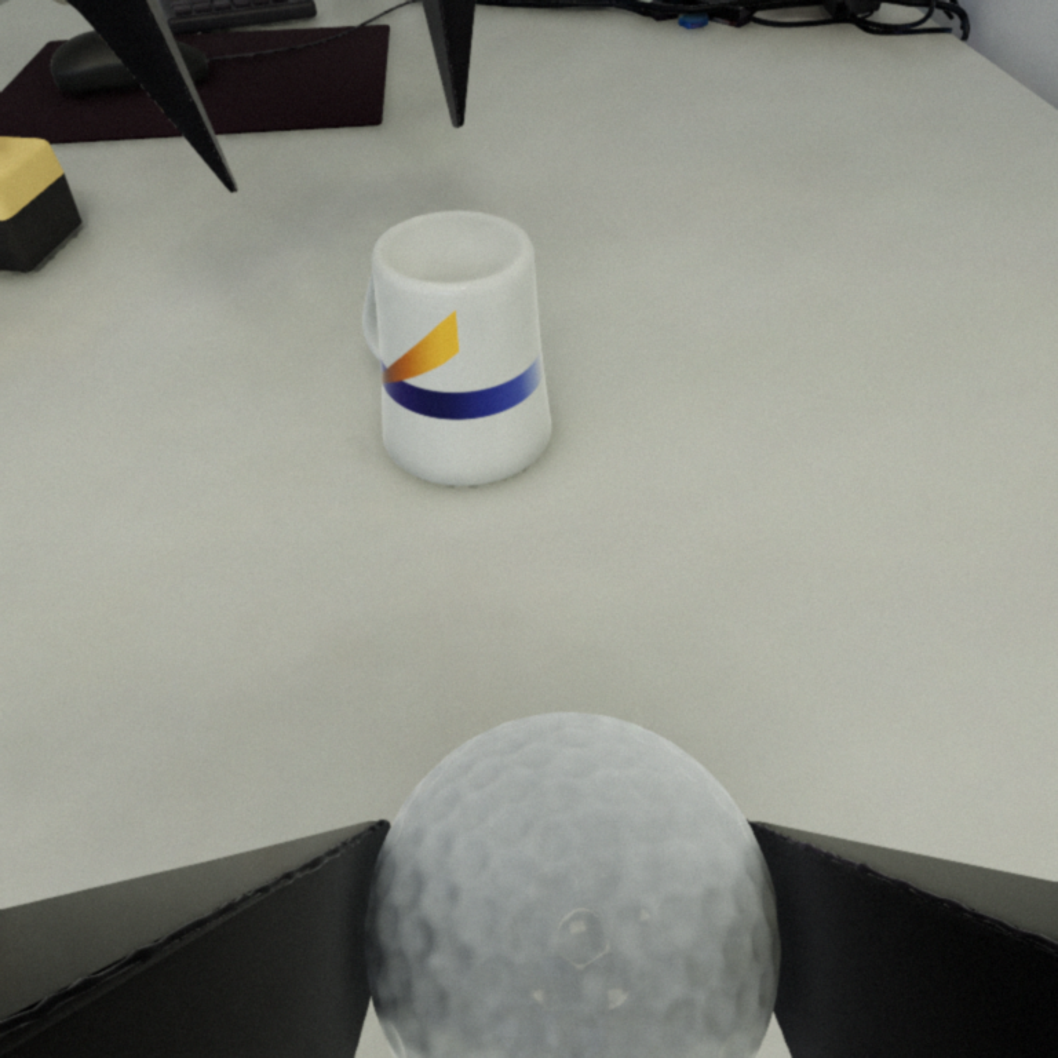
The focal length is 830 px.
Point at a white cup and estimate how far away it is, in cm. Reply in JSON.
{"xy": [474, 283], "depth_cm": 32.5}
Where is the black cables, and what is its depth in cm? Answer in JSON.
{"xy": [646, 13], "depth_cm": 86.5}
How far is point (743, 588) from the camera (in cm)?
34.6
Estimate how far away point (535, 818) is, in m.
0.075
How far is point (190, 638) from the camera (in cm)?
33.2
